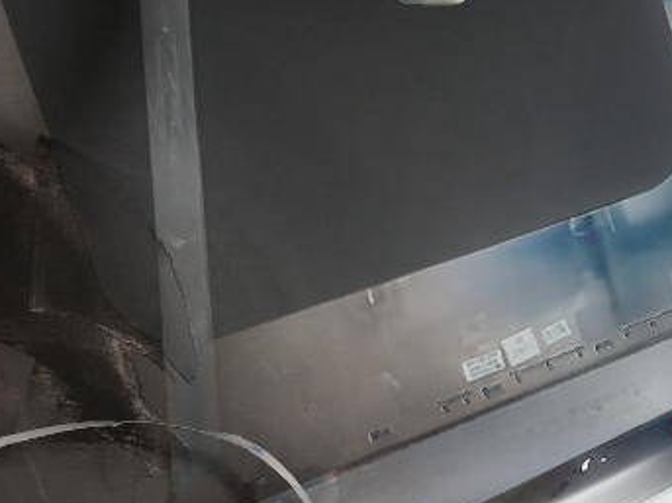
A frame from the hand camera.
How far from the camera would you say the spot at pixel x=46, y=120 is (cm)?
Approximately 27.4 centimetres.
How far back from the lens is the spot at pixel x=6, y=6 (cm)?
Approximately 27.3 centimetres.
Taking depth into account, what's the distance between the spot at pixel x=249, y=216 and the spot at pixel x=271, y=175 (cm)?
Approximately 1.5 centimetres.
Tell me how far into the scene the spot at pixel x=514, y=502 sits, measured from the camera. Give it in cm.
Approximately 26.7 centimetres.
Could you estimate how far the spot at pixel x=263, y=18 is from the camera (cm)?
Approximately 28.9 centimetres.
